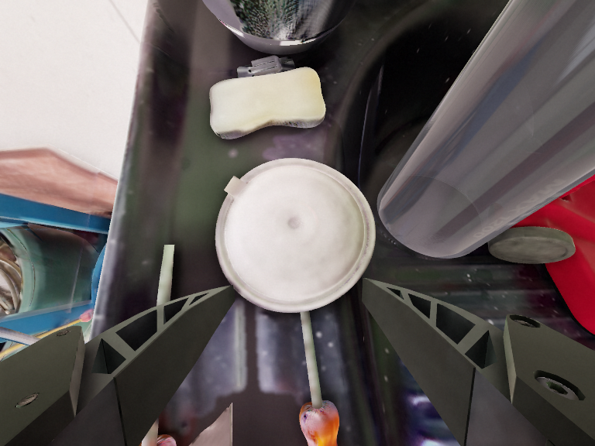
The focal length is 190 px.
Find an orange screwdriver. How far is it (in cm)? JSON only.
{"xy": [311, 415], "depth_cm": 10.3}
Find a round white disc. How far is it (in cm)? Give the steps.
Pixel: (321, 251)
Endpoints: (215, 235), (375, 235)
Apparent size = 375 - 215 = 160 px
Actual size ≈ 10.3 cm
Distance from the camera = focal length · actual size / apparent size = 190 · 10.3 / 160 = 12.2 cm
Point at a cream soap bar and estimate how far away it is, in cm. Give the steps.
Pixel: (289, 104)
Endpoints: (210, 111), (322, 95)
Apparent size = √((322 - 210)² + (111 - 95)²) = 113 px
Actual size ≈ 8.4 cm
Distance from the camera = focal length · actual size / apparent size = 190 · 8.4 / 113 = 14.1 cm
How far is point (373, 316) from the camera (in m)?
0.11
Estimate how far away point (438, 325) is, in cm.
8.0
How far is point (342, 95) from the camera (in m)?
0.15
